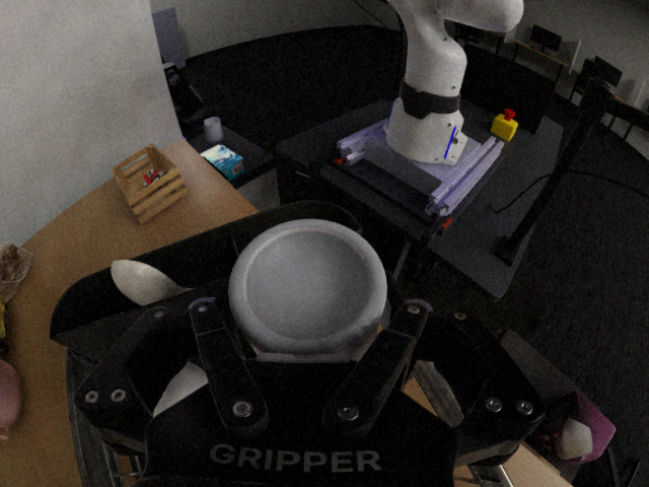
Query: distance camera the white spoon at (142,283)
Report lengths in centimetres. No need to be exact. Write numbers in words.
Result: seventeen centimetres
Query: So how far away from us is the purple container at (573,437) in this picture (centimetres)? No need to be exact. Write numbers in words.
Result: thirty centimetres
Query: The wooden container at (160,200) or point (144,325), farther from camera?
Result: the wooden container at (160,200)
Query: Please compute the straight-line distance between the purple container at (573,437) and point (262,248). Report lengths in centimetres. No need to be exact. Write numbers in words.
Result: sixty-six centimetres
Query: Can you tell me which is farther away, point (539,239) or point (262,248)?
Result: point (539,239)
